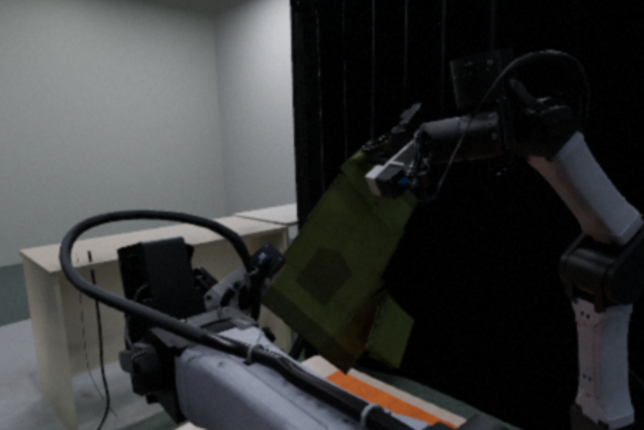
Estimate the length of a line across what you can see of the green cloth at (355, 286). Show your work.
Physical size ≈ 29.6 cm
Edge pixels: (315, 348), (416, 197)
Size in the image = √((416 − 315)² + (348 − 197)²) = 182 px
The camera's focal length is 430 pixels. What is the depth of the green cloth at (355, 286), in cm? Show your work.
Depth = focal length × physical size ÷ size in the image = 430 × 29.6 ÷ 182 = 69.9 cm
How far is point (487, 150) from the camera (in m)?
0.530
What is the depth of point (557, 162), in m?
0.550
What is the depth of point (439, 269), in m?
2.079
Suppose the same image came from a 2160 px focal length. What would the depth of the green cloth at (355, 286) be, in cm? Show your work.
Depth = focal length × physical size ÷ size in the image = 2160 × 29.6 ÷ 182 = 351.3 cm
